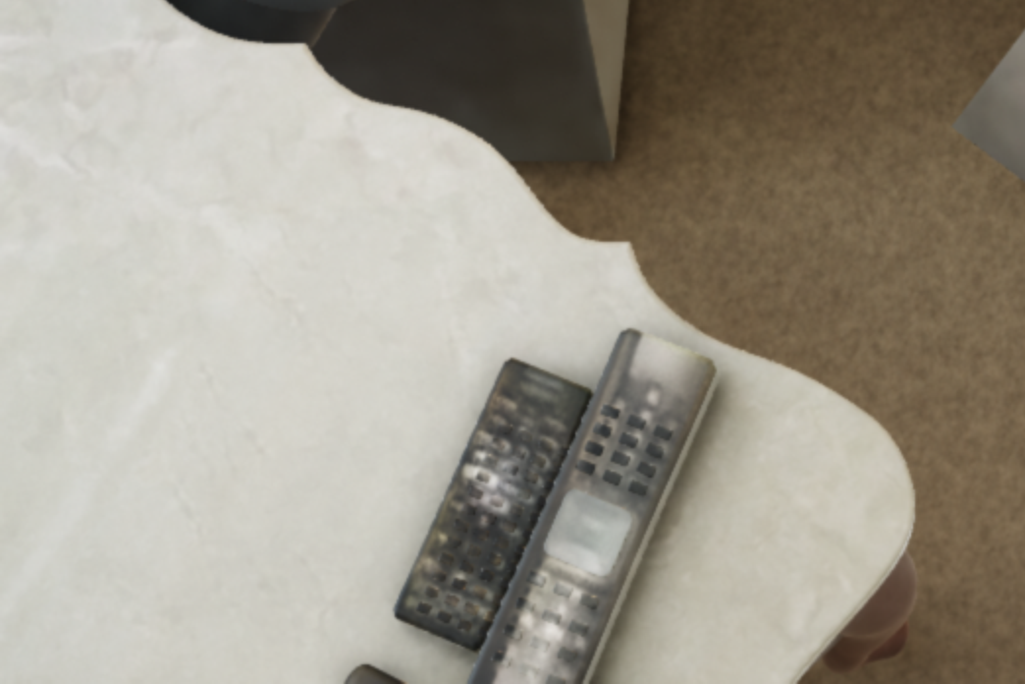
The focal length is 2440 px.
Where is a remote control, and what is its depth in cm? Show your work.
Location: (637, 390)
Opposite edges: (546, 502), (646, 546)
Size in the image = √((646 - 546)² + (546 - 502)²) = 109 px
Actual size ≈ 4.9 cm
Distance from the camera = focal length × actual size / size in the image = 2440 × 4.9 / 109 = 109.7 cm
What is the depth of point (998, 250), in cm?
171.3
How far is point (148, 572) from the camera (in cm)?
112.9
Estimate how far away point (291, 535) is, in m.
1.13
